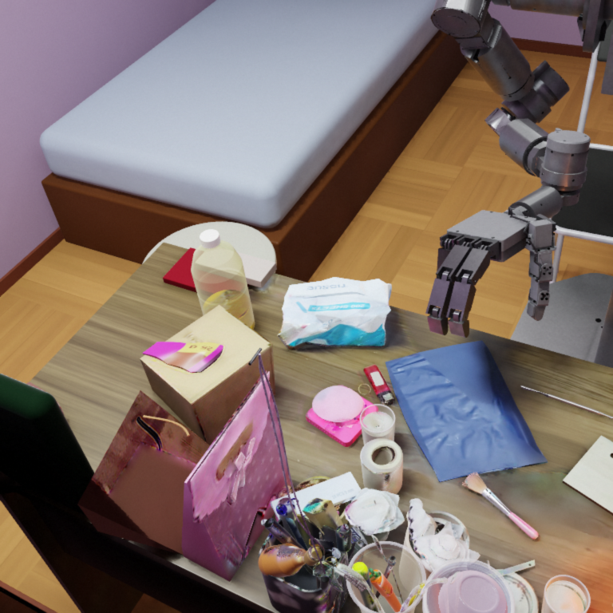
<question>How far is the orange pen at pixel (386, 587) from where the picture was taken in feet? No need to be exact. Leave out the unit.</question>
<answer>3</answer>
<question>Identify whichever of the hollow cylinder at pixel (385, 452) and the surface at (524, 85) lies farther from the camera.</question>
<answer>surface at (524, 85)</answer>
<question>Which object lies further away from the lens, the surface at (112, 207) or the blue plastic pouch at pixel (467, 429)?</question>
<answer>surface at (112, 207)</answer>
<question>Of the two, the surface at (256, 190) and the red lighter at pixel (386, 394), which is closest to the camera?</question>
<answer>red lighter at pixel (386, 394)</answer>
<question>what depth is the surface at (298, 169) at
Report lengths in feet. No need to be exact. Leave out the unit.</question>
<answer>7</answer>
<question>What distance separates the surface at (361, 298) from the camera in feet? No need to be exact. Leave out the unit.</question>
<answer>4</answer>
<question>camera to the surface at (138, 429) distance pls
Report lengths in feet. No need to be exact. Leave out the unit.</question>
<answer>3</answer>
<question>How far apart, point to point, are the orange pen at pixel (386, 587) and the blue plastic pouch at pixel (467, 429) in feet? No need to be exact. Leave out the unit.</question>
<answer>1</answer>
